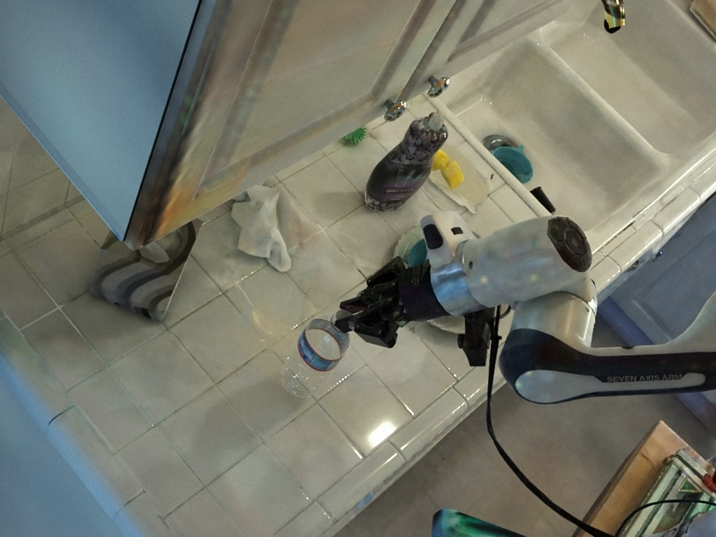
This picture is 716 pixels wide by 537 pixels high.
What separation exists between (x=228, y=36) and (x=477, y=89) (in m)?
1.57

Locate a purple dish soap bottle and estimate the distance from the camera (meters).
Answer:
(394, 176), 1.744 meters

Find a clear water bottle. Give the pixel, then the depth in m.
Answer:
[312,370], 1.484 m

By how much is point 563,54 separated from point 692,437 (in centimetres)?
119.7

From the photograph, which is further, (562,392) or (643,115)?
(643,115)

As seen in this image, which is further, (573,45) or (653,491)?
(573,45)

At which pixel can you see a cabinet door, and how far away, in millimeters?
(239, 126), 983 millimeters

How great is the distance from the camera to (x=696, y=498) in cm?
186.9

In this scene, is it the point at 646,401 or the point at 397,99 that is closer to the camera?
the point at 397,99

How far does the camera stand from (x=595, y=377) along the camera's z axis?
1.19 metres

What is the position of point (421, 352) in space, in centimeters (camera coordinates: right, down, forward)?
(10.2, 13.5, 170.6)

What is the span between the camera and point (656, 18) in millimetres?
2491

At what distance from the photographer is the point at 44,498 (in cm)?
166.4

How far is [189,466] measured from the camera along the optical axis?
146.8 cm

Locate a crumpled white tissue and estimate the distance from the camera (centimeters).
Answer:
(263, 219), 168.3 centimeters

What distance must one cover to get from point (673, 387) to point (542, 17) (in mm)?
535

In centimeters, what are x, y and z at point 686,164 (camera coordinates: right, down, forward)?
(67.9, -21.5, 218.1)

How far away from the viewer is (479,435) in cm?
276.6

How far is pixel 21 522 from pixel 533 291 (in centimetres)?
107.4

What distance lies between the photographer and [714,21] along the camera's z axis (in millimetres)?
2418

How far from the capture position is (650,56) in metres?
2.54
